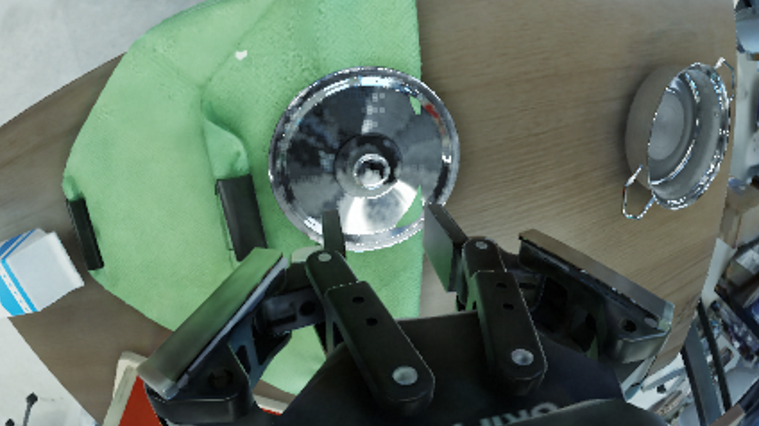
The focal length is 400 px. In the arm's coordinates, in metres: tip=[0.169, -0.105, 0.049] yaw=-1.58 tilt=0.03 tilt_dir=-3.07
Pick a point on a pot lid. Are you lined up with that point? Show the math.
Pot lid: pixel (371, 156)
Where the gripper would land: (369, 195)
Error right in the picture ≈ 0.000 m
Error up in the picture ≈ 0.024 m
Picture right, in the arm's axes = (cos(yaw), sin(yaw)) = (cos(-1.58), sin(-1.58)) = (-0.009, -1.000)
Picture up, in the arm's axes = (-sin(yaw), cos(yaw)) = (1.000, -0.009)
Move = error right * picture right + error up * picture up = 0.000 * (-0.009, -1.000) + 0.024 * (1.000, -0.009) = (0.024, 0.000) m
New position = tip + move = (0.169, -0.105) + (0.024, 0.000) = (0.193, -0.105) m
Length of the move = sqrt(0.024^2 + 0.000^2) = 0.024 m
Lined up (within 0.02 m)? 0.024 >= 0.02, so no
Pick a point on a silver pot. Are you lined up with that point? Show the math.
Silver pot: pixel (686, 104)
Where the gripper would land: (369, 195)
Error right in the picture ≈ 0.238 m
Error up in the picture ≈ 0.057 m
Picture right, in the arm's axes = (cos(yaw), sin(yaw)) = (cos(-1.58), sin(-1.58)) = (-0.009, -1.000)
Picture up, in the arm's axes = (-sin(yaw), cos(yaw)) = (1.000, -0.009)
Move = error right * picture right + error up * picture up = 0.238 * (-0.009, -1.000) + 0.057 * (1.000, -0.009) = (0.055, -0.239) m
New position = tip + move = (0.169, -0.105) + (0.055, -0.239) = (0.224, -0.344) m
Length of the move = sqrt(0.055^2 + (-0.239)^2) = 0.245 m
Lined up (within 0.02 m)? 0.245 >= 0.02, so no
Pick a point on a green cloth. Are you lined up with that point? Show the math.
Green cloth: pixel (247, 56)
Where the gripper would land: (369, 195)
Error right in the picture ≈ -0.056 m
Error up in the picture ≈ 0.072 m
Picture right, in the arm's axes = (cos(yaw), sin(yaw)) = (cos(-1.58), sin(-1.58)) = (-0.009, -1.000)
Picture up, in the arm's axes = (-sin(yaw), cos(yaw)) = (1.000, -0.009)
Move = error right * picture right + error up * picture up = -0.056 * (-0.009, -1.000) + 0.072 * (1.000, -0.009) = (0.073, 0.055) m
New position = tip + move = (0.169, -0.105) + (0.073, 0.055) = (0.242, -0.050) m
Length of the move = sqrt(0.073^2 + 0.055^2) = 0.091 m
Lined up (within 0.02 m)? 0.091 >= 0.02, so no
